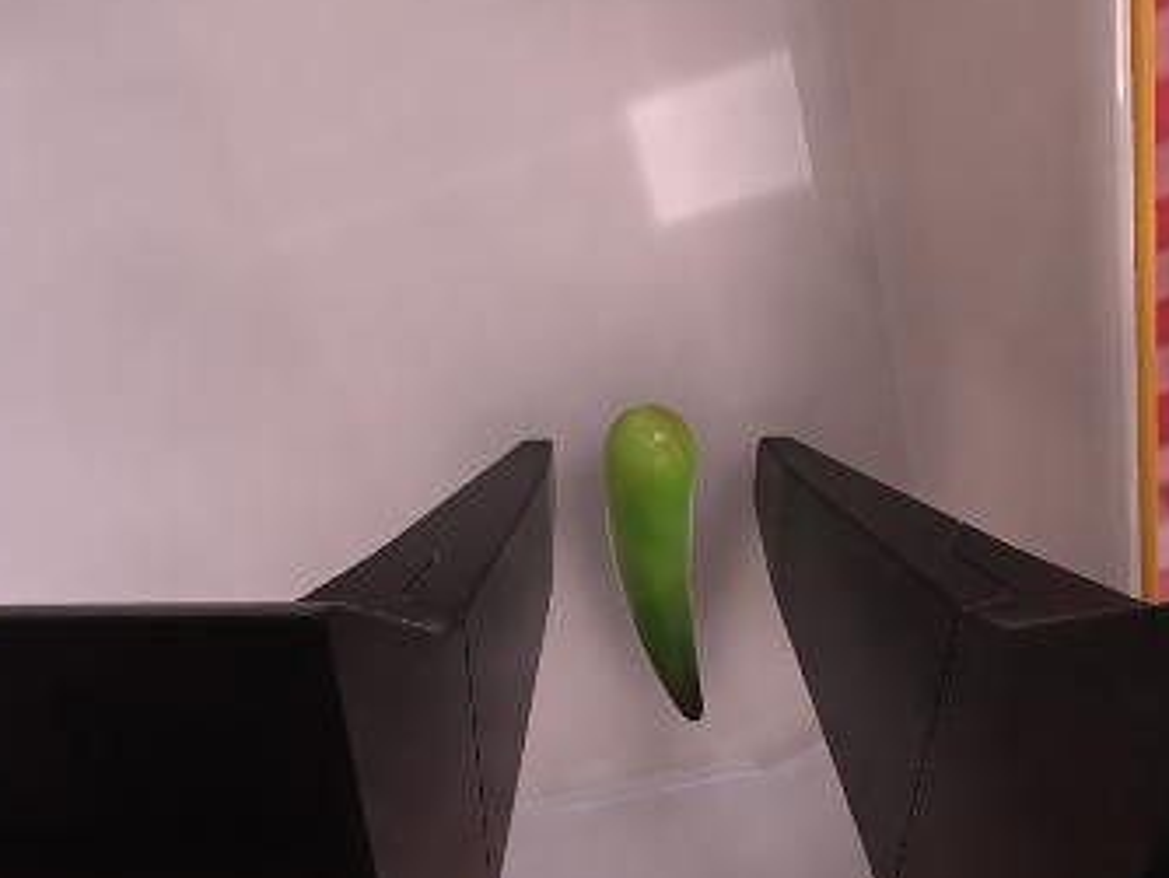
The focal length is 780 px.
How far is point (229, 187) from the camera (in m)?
0.100
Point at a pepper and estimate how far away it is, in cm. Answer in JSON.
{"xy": [663, 442], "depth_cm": 9.9}
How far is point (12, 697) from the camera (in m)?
0.039
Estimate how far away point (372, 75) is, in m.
0.094
